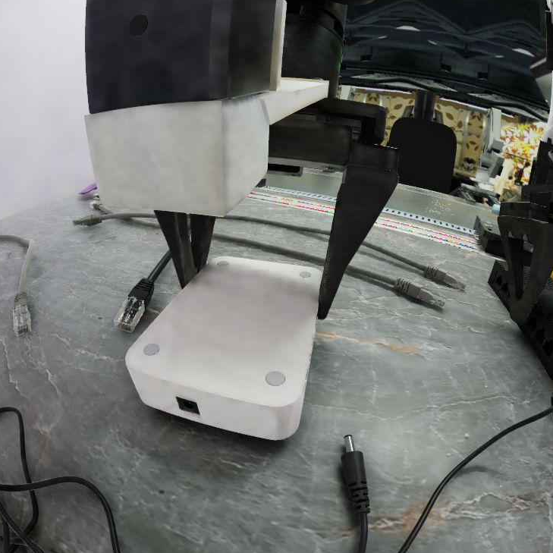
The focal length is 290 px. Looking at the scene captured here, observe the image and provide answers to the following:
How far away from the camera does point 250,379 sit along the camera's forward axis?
0.094 meters

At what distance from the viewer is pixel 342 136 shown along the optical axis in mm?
98

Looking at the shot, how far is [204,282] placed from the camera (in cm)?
15.0

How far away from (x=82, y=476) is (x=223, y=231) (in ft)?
0.886

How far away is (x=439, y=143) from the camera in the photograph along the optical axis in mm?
1506

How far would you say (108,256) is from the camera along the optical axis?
0.800 feet

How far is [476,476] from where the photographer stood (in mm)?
77

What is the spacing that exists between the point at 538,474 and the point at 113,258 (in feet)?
1.098

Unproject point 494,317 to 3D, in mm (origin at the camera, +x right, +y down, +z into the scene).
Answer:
(170, 34, 180)

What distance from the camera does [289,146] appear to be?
103 mm

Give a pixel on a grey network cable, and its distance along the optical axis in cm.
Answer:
[442,273], 22.6 cm

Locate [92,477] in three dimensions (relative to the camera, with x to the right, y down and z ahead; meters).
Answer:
(-0.072, 0.075, 0.076)

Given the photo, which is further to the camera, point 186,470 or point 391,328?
point 391,328

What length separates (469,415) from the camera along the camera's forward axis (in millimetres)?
106

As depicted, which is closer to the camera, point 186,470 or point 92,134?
point 92,134

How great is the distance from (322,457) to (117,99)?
0.123 m

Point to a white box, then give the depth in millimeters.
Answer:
(218,332), 115 millimeters

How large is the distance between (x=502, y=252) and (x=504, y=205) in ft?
0.701

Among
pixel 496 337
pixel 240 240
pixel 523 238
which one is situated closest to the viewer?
pixel 523 238
